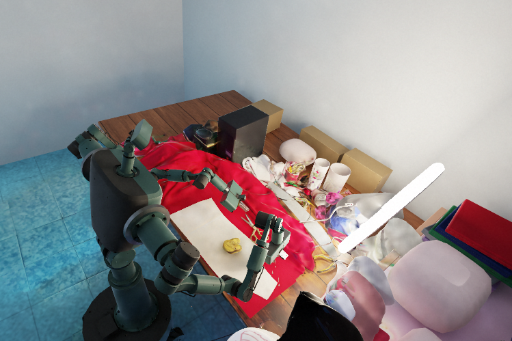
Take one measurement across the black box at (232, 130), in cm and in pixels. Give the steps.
Real span ≈ 38.4 cm
Endpoints: (207, 120), (264, 143)
Span in pixels = √((264 − 207)² + (143 − 120)²) = 61 px
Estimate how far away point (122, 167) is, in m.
1.00
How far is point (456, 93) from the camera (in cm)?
133.1
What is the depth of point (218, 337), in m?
1.86
